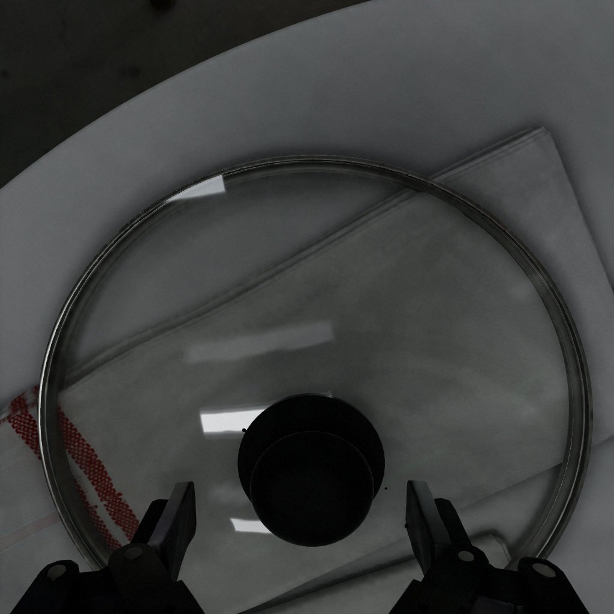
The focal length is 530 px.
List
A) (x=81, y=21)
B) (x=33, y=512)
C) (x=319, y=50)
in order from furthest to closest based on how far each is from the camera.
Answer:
(x=81, y=21)
(x=33, y=512)
(x=319, y=50)

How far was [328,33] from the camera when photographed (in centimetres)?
21.3

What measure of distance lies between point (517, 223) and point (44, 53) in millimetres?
915

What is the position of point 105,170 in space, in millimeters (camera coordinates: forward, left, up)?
(225, 87, 59)

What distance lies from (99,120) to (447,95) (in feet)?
0.478

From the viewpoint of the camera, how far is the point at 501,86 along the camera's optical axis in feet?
0.710

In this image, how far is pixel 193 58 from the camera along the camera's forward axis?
86.7cm

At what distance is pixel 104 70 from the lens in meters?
0.872

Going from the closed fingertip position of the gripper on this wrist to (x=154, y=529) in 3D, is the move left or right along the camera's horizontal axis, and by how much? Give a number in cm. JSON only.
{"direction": "left", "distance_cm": 4.3}

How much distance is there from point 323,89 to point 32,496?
0.751 feet

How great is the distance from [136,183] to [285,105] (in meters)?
0.072

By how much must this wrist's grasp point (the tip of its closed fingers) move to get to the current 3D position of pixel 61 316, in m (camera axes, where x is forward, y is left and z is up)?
(0.023, 0.101, 0.063)

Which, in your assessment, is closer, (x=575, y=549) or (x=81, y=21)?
(x=575, y=549)

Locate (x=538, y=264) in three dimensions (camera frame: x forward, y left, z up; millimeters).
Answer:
(214, -95, 17)

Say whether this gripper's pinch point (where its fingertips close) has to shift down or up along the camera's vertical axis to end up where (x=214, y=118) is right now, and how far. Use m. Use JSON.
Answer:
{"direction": "up", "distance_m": 0.146}

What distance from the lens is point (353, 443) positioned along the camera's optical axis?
0.203 meters

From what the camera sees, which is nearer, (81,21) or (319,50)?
(319,50)

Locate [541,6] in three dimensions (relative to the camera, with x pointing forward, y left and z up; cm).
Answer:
(21.0, -9.4, 12.0)

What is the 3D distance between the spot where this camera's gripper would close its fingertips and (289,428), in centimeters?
2.1

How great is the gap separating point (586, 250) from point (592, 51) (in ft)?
0.265

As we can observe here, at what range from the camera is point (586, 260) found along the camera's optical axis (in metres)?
0.224

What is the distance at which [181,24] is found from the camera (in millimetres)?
857

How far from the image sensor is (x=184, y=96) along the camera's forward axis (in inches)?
8.61

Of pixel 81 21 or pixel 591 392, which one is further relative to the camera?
pixel 81 21

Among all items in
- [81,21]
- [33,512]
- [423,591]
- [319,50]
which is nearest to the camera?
[423,591]

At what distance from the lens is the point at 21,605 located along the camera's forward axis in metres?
0.127

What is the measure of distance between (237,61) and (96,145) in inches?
2.74
